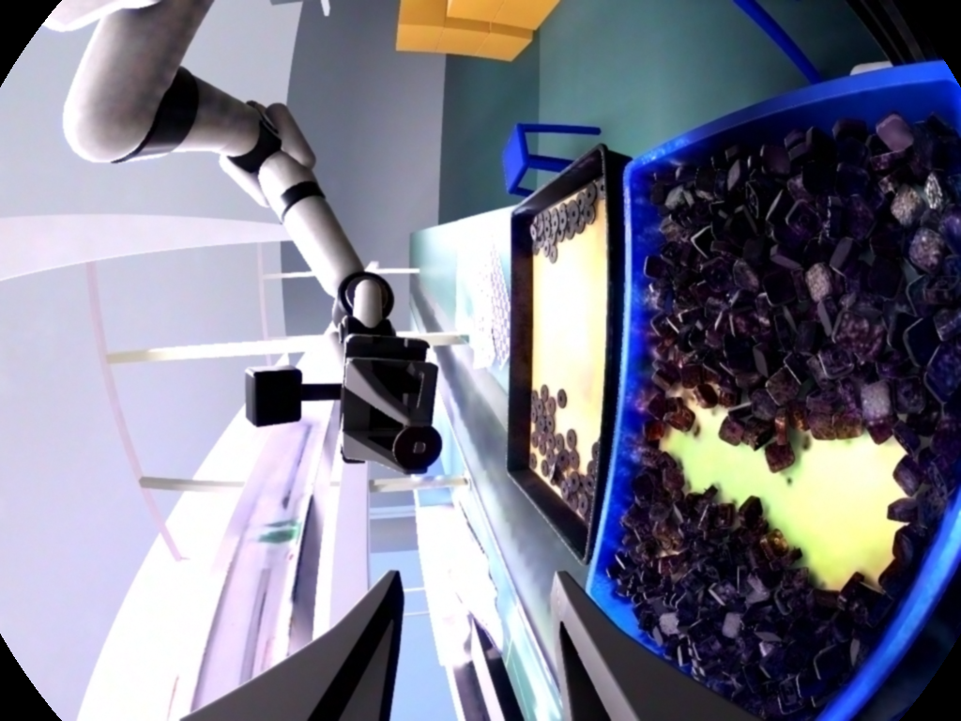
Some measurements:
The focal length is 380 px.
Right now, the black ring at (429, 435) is 0.12 m from the gripper tips.
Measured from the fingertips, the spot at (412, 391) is 0.18 m away.
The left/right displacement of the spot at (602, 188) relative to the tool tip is 0.15 m right.
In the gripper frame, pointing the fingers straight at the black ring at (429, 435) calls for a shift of 0.03 m left and 0.01 m down.
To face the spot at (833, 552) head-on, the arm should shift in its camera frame down.
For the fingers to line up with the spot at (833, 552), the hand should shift 0.23 m right.
